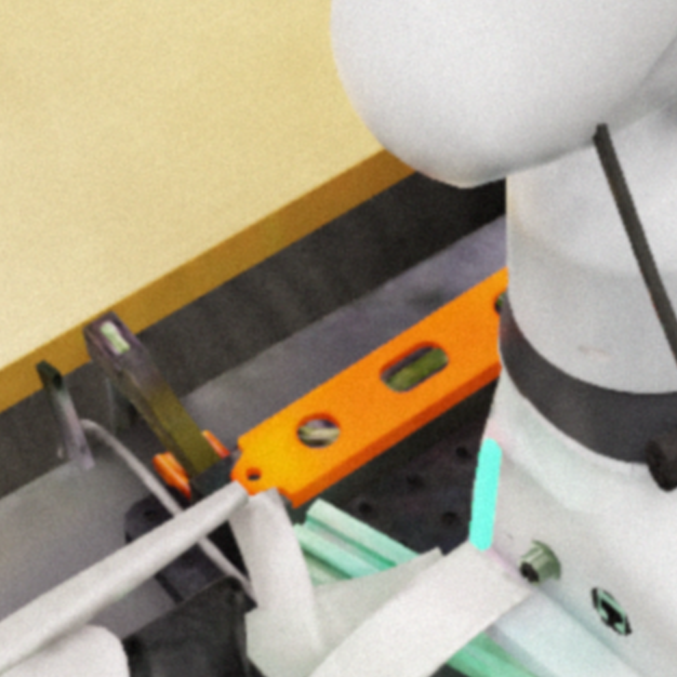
- What's the camera's distance to pixel (636,515)? (in feet)
- 6 feet
- Tell me if pixel (87,515) is farther away than pixel (539,171). Answer yes or no.
- yes
- Determine the distance from pixel (636,515) to pixel (87,515). (in feet)
- 1 foot
- How far away does pixel (94,518) sit from the point where this was shot? (in feet)
- 7 feet
- Please tell me the depth of pixel (479,602) as seen from the camera. (in feet)
- 6 feet
- Quick sanity check: pixel (444,340) more than 4 feet out from the camera? Answer yes or no.
- yes
- Judging from the image, how far is pixel (444,340) from pixel (539,171)? (in feet)
- 1 foot
